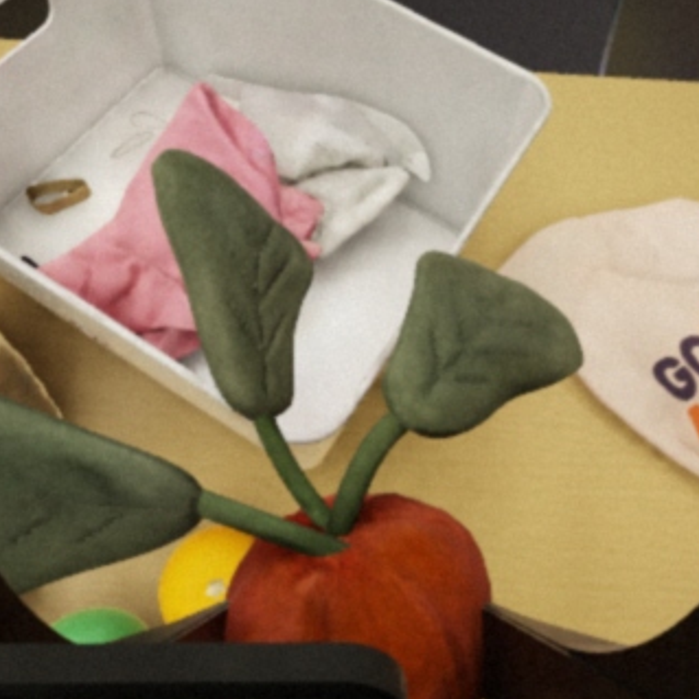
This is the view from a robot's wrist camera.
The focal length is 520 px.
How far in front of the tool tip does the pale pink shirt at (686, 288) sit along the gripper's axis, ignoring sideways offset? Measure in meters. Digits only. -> 0.300
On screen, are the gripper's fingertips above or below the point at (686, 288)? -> below
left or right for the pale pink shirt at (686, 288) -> right
